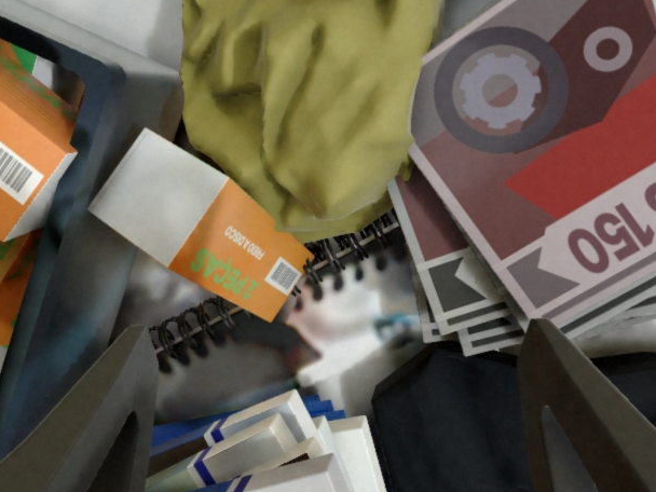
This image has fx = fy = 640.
Is the surface at (555, 250) nearer to the camera than the surface at (222, 127), or the other way round? Use a full sentence.
When the surface at (222, 127) and the surface at (555, 250) are compared by distance to the camera, the closer is the surface at (555, 250).
Is the surface at (5, 222) nearer to the camera than the surface at (246, 11), or the other way round? Use a full sentence.
When the surface at (246, 11) and the surface at (5, 222) are compared by distance to the camera, the closer is the surface at (5, 222).
Is the surface at (33, 156) at a shallower depth than the surface at (381, 481)?
Yes.
